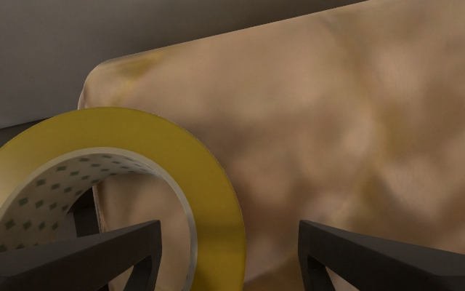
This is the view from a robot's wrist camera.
The distance separating the point at (38, 84) from the fingertips is 0.404 meters.
The separation between the fingertips and the point at (274, 104) measures 0.089 meters.
Relative to the gripper's fingertips, the point at (308, 38) is positioned 0.048 meters right, 0.079 meters up and 0.097 meters forward.
